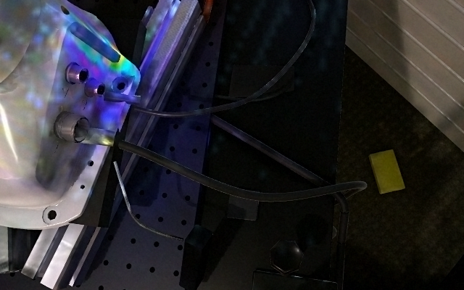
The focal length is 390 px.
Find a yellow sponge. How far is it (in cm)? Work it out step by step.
Location: (387, 164)
Edges: (380, 151), (392, 191)
Size in the image = √((392 - 380)² + (191 - 151)²) = 42 px
Real size ≈ 11.6 cm
Distance = focal length · real size / size in the image = 390 · 11.6 / 42 = 107.7 cm
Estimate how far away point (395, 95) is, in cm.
116.4
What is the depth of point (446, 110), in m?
0.869
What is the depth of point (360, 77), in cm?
119.2
